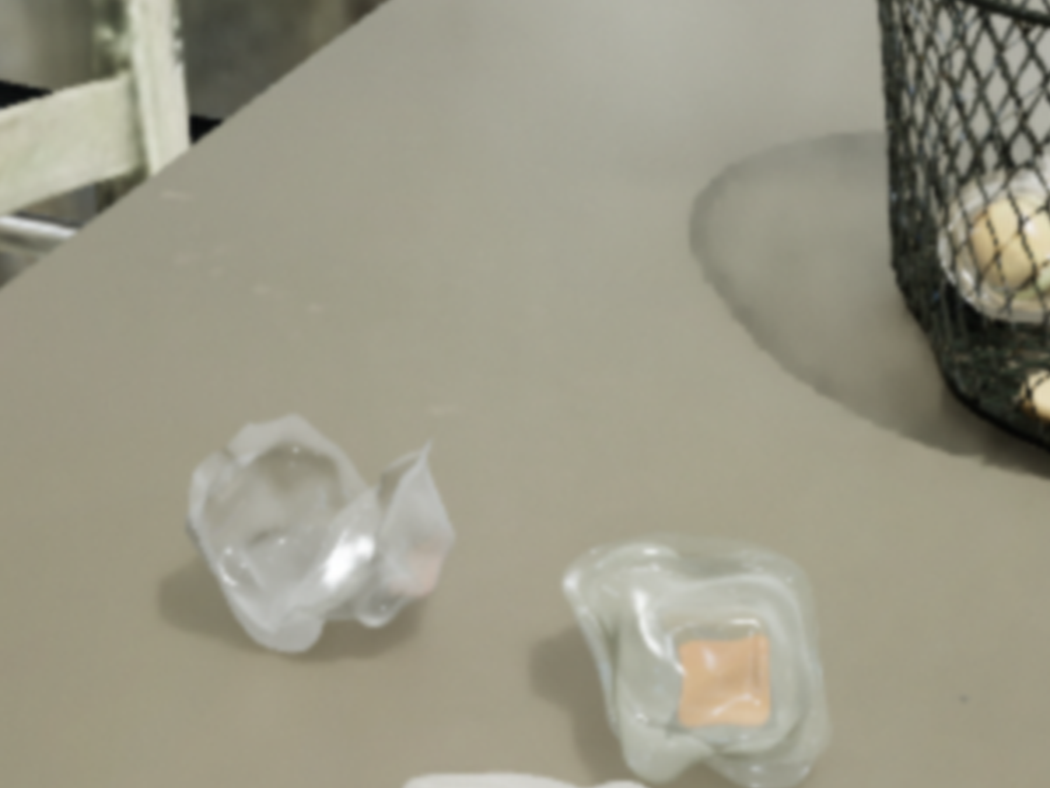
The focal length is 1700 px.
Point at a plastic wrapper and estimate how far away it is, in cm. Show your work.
Location: (722, 618)
Edge pixels: (680, 533), (714, 769)
Size in pixels = √((714 − 680)² + (769 − 533)²) = 238 px
Actual size ≈ 4.3 cm
Distance from the camera = focal length × actual size ÷ size in pixels = 1700 × 4.3 ÷ 238 = 30.7 cm
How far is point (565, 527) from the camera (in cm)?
36.4
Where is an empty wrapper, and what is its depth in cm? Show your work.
Location: (271, 534)
Edge pixels: (200, 556), (436, 497)
Size in pixels = √((436 − 200)² + (556 − 497)²) = 243 px
Actual size ≈ 4.5 cm
Distance from the camera = focal length × actual size ÷ size in pixels = 1700 × 4.5 ÷ 243 = 31.5 cm
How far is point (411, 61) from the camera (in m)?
0.596
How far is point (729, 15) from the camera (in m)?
0.657
